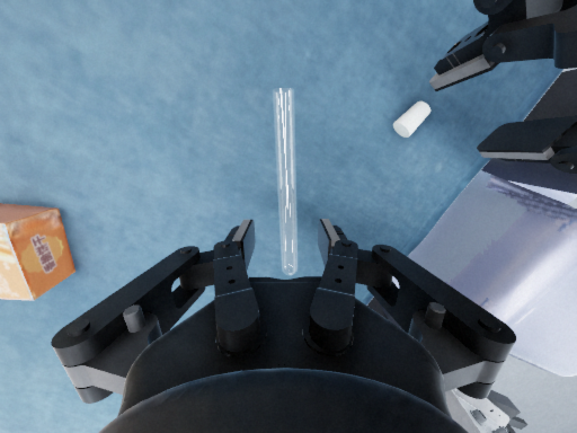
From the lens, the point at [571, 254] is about 9.3 inches away.
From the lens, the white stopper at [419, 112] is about 7.5 inches away.
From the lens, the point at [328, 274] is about 3.2 inches away.
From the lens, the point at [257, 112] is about 8.1 inches away.
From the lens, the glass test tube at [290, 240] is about 9.1 inches away.
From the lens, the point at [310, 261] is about 10.4 inches away.
